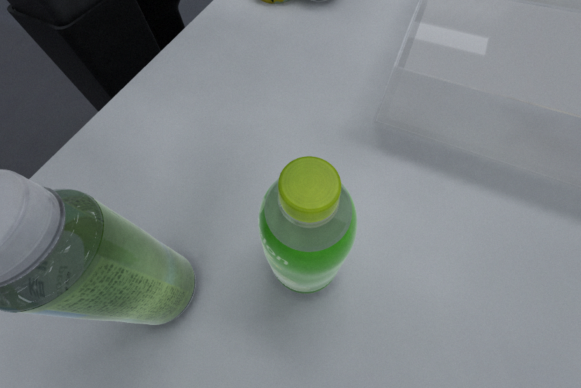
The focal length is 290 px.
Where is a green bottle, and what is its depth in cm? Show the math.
Location: (311, 269)
Edge pixels: (259, 233), (354, 241)
Size in the image = √((354 - 259)² + (241 - 233)²) = 95 px
Real size ≈ 5.4 cm
Distance = focal length × real size / size in the image = 290 × 5.4 / 95 = 16.5 cm
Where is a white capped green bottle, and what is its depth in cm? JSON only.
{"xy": [99, 281], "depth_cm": 13.5}
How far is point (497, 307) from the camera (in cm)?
23.5
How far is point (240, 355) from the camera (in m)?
0.228
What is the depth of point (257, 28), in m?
0.447
